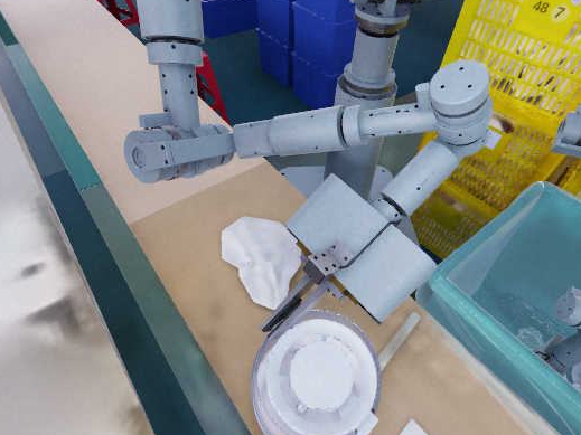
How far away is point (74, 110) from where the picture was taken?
0.973 m

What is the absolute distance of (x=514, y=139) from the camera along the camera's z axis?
3.214 feet

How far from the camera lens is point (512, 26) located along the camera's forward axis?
0.821m

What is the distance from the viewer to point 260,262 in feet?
2.082

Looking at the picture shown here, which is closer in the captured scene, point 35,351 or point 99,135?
point 35,351

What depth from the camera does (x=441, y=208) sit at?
131.1cm

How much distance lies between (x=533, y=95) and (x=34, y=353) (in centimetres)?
114.2

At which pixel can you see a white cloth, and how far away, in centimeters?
(269, 256), 65.1 centimeters

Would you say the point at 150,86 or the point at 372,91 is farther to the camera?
the point at 150,86

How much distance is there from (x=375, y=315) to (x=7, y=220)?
29.6 centimetres

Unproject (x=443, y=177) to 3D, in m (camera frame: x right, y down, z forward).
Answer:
(0.169, -0.044, 0.353)

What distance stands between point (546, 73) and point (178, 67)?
93.1 cm

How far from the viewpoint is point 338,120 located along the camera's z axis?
0.390 metres

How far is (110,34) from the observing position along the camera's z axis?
1.300 m

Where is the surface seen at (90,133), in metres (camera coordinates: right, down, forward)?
(-0.524, -0.222, 0.906)

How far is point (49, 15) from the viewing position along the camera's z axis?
1.394 m

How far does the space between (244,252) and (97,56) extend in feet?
3.278

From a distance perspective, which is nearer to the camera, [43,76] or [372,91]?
[372,91]
